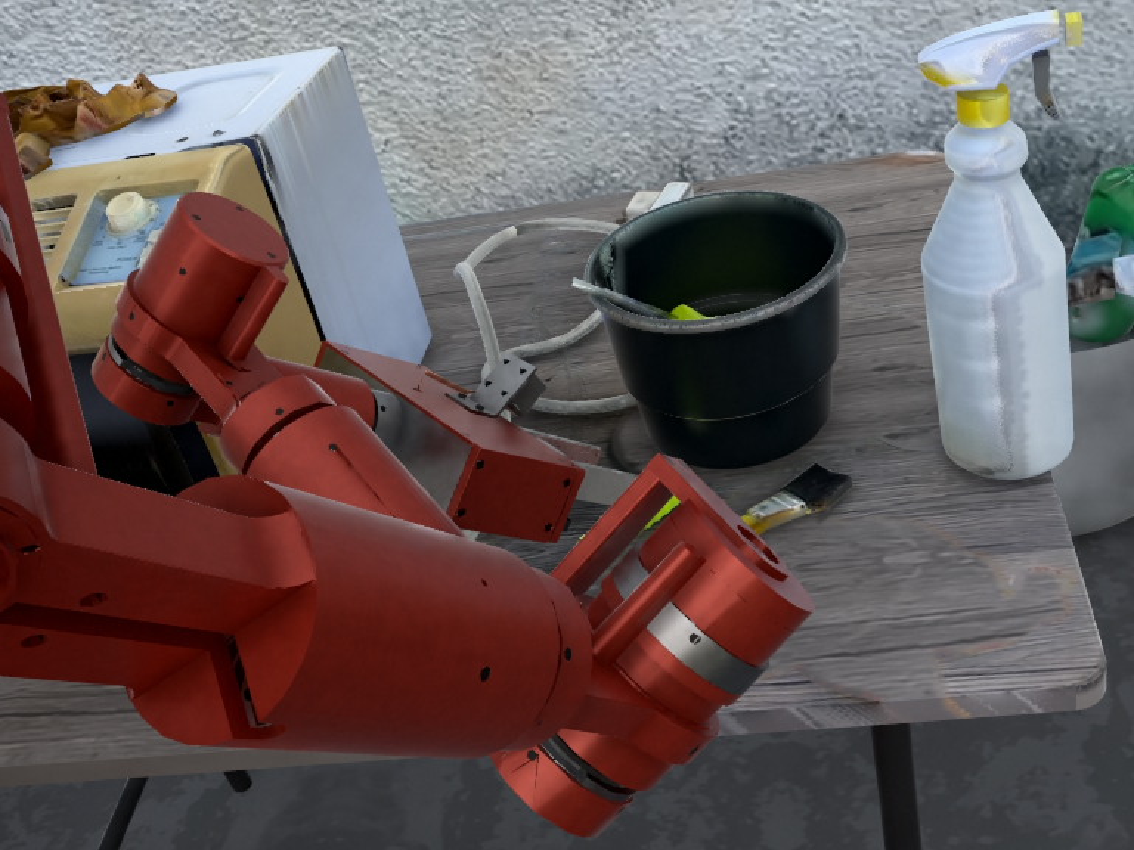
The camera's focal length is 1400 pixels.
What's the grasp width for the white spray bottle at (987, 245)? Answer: My estimate is 7.8 cm.
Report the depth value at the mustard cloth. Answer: Roughly 91.0 cm from the viewpoint.
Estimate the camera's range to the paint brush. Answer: Depth: 86.5 cm.
